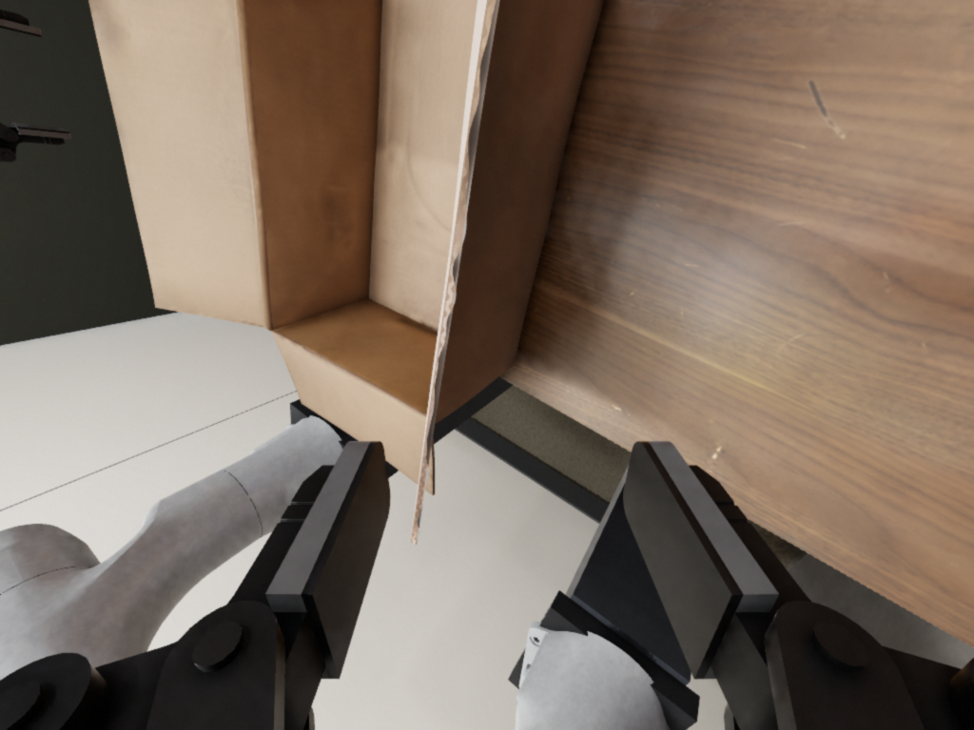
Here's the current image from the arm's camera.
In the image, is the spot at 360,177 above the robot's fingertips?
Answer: yes
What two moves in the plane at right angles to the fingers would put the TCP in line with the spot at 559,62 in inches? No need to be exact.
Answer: 2in right; 5in up
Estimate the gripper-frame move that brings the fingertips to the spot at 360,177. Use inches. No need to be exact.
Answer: 5in left; 2in up; 15in forward
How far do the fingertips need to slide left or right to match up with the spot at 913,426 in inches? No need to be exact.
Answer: 11in right
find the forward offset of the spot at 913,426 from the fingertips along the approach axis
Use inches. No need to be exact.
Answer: 5in
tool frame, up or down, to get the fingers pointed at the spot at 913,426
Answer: down
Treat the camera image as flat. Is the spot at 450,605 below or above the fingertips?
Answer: below
